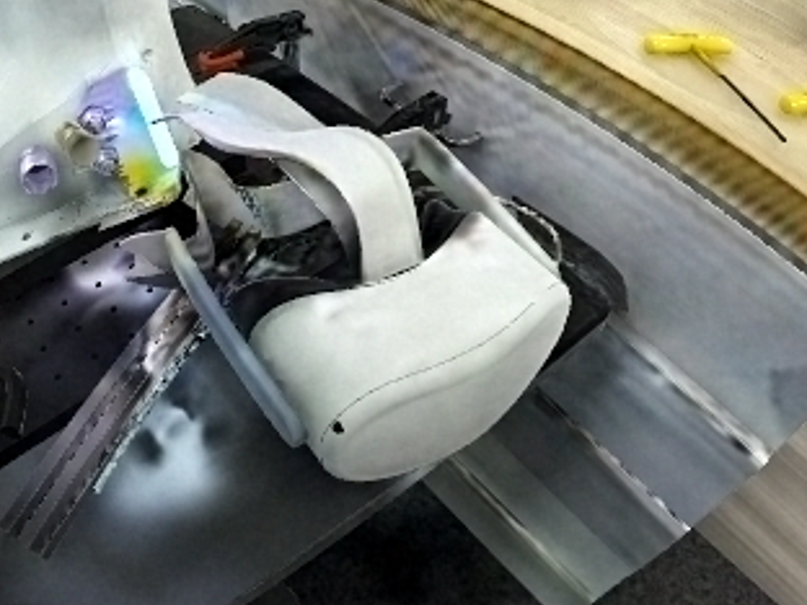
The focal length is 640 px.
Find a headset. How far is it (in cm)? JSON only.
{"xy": [306, 363], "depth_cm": 26.9}
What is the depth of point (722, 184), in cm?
34.8
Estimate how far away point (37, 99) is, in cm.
30.3
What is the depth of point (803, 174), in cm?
31.6
